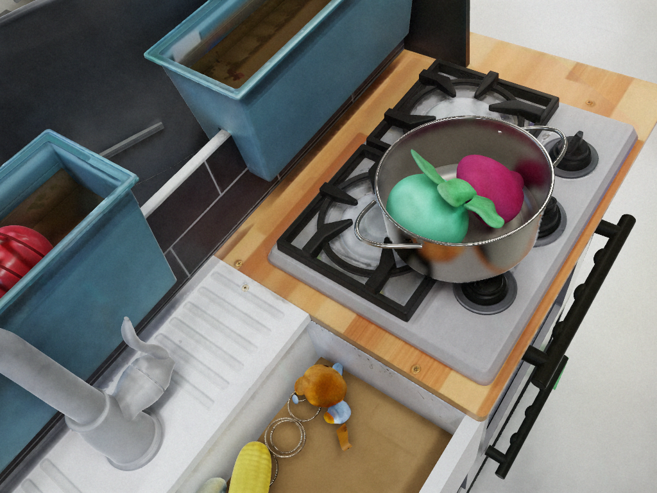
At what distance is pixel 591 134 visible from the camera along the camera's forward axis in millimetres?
529

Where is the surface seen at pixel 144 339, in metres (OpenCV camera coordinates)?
(-0.161, 0.081, 0.494)

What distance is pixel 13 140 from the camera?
0.494 metres

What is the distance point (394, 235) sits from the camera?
1.393 ft

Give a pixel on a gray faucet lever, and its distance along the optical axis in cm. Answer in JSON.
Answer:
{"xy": [147, 368], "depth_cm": 40.8}

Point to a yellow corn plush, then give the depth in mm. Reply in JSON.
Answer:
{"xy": [256, 468], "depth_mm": 484}

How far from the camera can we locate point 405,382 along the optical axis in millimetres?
458

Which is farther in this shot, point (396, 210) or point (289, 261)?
point (289, 261)

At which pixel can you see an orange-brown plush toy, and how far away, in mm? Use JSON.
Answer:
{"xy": [324, 391], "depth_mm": 509}

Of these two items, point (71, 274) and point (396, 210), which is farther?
point (396, 210)

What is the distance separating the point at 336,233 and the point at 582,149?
23.0 centimetres

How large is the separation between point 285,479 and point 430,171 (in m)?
0.299

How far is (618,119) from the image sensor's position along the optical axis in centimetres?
55.4

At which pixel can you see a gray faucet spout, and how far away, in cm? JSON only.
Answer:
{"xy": [66, 395], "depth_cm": 34.5}

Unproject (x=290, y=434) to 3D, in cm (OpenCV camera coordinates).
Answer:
(-3.5, 17.4, 52.2)

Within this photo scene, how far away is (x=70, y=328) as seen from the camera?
38.2 cm

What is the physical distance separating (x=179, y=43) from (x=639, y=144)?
16.74 inches

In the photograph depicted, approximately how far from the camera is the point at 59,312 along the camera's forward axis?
366mm

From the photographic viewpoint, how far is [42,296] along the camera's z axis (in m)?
0.347

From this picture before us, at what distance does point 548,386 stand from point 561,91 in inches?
16.99

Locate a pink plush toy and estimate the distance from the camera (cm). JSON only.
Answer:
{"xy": [500, 199], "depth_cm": 41.5}

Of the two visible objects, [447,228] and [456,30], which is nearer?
[447,228]
